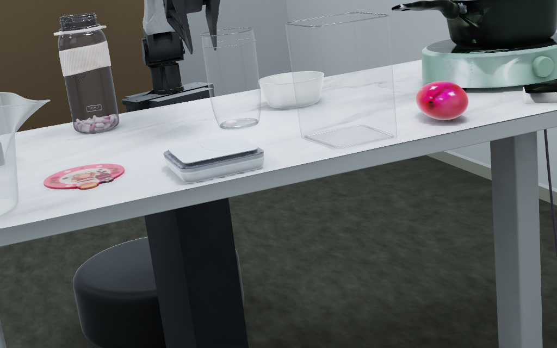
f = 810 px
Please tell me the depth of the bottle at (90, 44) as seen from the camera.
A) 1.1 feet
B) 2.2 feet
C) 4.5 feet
C)
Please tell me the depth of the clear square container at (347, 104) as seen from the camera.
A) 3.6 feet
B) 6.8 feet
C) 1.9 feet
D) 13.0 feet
A)
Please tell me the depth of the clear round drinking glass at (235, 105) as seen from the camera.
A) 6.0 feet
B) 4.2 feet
B)
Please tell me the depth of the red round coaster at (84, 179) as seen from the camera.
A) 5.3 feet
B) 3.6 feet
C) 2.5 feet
B)
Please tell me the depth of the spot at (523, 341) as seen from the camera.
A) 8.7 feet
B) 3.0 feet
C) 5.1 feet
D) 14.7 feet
C)
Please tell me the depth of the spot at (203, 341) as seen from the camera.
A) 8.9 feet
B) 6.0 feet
B)
